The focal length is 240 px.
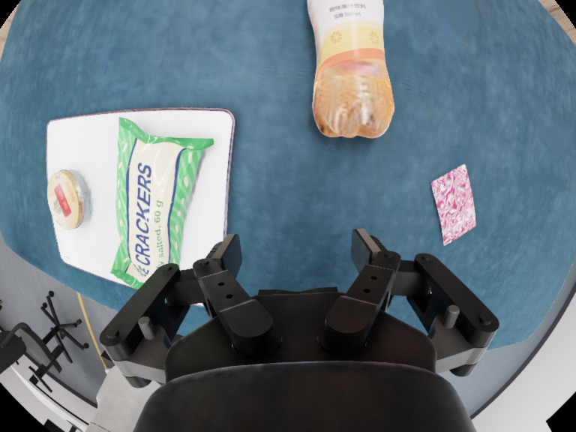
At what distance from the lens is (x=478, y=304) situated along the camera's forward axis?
0.203ft

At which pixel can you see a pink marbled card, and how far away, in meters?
(457, 224), 0.230 meters

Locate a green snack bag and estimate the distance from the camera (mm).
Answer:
(146,204), 184 mm

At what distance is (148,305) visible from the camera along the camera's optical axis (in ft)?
0.247

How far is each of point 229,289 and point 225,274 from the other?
0.037ft

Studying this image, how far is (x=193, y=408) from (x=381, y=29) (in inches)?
8.61

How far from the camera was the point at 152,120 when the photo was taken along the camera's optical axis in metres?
0.197

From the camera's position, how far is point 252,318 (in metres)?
0.061

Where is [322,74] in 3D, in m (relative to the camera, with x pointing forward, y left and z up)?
(0.148, -0.025, 0.102)

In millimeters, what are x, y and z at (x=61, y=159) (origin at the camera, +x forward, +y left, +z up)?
(205, 300, 75)

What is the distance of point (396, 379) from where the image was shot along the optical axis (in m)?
0.025

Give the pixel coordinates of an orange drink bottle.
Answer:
(345, 96)

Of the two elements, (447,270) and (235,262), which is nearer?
(447,270)

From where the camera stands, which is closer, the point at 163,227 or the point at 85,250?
the point at 163,227

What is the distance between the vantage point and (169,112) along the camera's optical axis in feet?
0.640

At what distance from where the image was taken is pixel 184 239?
0.235m

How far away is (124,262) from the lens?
0.732ft

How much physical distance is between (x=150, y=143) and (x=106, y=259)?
189 mm

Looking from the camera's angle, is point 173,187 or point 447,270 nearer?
point 447,270

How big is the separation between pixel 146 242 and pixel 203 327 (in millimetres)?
165

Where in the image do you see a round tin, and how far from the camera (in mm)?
(87, 206), 216 mm
